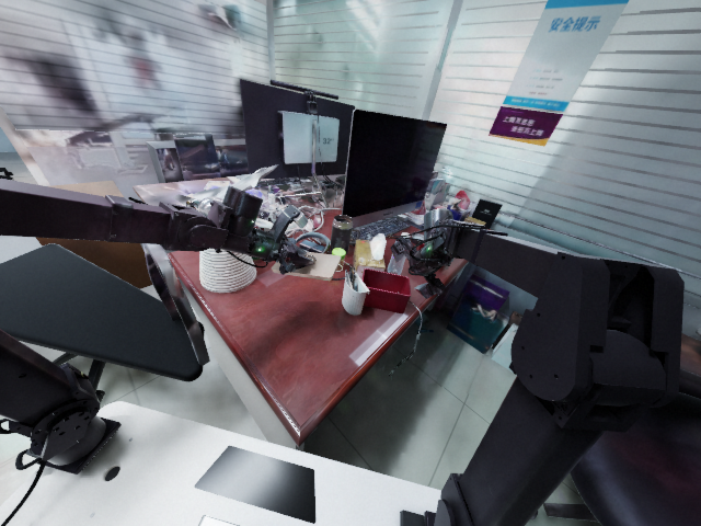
<question>Judging by depth only, is the white pen holder at [355, 302] nearer to the viewer than the office chair at [46, 287]? Return a boolean.</question>
<answer>true</answer>
<question>Need the farther of point [434, 448] and the large monitor at [376, 145] from the camera. Answer in a sentence.</question>
<answer>Point [434, 448] sits farther back.</answer>
<question>How far back from the lens is point [514, 313]? (in centimeters) Answer in a sentence.</question>
<answer>I'd say 148.1 centimetres.</answer>
<question>closer to camera: point [632, 296] or point [217, 250]? Answer in a sentence.</question>
<answer>That would be point [632, 296].</answer>
<question>I need to know if point [44, 414] is closer than 10 centimetres to the camera. Return a boolean.</question>
<answer>false</answer>
<question>How far is point [403, 118] from where the picture was taken? (in centimeters) Tell me briefly.</question>
<answer>Looks like 87.5 centimetres.</answer>
<question>Tell me if point [411, 407] is nearer to the camera than 60 centimetres. Return a boolean.</question>
<answer>false</answer>
<question>how far is it the large monitor at [376, 145] to the office chair at [46, 287]
(in centimeters) Answer in a sentence.</question>
<answer>It comes to 140.2 centimetres.</answer>
